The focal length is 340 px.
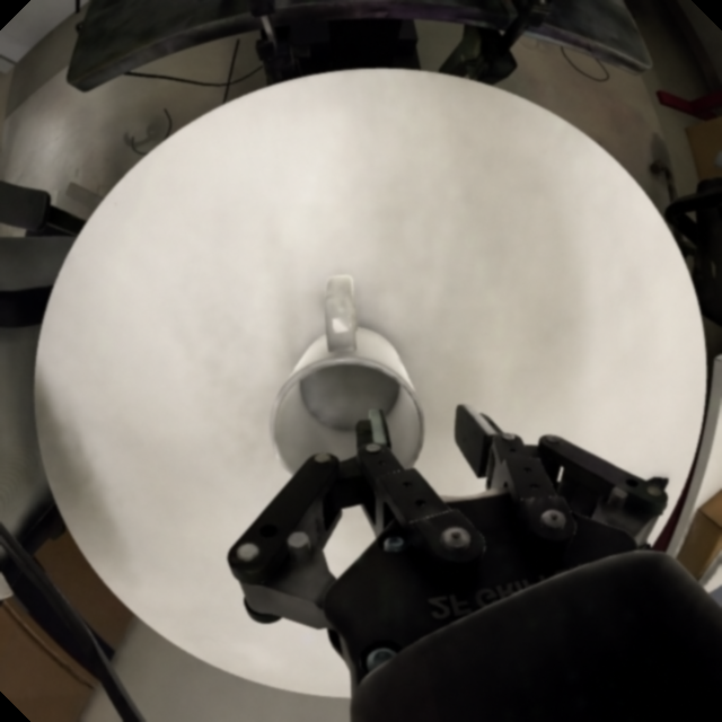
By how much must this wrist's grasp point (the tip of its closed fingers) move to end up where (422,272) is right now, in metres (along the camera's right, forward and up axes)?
(0.017, 0.077, 0.099)

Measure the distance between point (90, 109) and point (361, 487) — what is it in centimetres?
160.4

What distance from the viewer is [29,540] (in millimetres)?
248

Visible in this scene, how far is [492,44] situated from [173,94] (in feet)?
3.77

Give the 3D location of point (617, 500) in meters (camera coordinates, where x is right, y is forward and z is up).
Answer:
(0.081, 0.078, -0.044)

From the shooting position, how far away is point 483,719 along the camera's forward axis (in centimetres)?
2.0

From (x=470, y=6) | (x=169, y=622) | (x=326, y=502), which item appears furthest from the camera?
(x=169, y=622)

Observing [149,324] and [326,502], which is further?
[149,324]

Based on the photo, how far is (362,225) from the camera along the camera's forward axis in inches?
9.26

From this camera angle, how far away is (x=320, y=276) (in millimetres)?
243

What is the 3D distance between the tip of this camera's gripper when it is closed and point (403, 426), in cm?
4.9

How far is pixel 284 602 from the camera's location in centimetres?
6.5

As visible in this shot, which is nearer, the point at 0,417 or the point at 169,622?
the point at 0,417

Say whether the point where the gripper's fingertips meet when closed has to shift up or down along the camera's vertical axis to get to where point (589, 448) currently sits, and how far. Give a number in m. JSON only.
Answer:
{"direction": "down", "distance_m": 0.060}

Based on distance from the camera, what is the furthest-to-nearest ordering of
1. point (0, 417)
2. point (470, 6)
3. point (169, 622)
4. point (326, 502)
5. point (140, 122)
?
point (140, 122) → point (169, 622) → point (0, 417) → point (470, 6) → point (326, 502)

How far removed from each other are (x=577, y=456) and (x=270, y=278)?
225mm

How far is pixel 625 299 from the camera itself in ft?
0.84

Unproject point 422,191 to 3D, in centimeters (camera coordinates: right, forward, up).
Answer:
(4.7, 23.0, 12.9)

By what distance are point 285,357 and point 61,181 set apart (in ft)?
4.67

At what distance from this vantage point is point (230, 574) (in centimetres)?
31.2

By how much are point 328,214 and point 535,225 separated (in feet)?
0.55

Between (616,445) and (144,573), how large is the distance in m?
0.60

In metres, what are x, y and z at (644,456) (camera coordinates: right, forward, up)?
(0.352, 0.302, -0.118)

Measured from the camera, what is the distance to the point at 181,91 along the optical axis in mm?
777

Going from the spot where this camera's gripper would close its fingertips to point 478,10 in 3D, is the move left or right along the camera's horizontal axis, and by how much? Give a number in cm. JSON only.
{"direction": "right", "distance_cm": 6.8}

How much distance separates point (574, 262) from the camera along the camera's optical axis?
0.25 m

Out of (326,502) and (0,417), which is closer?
(326,502)
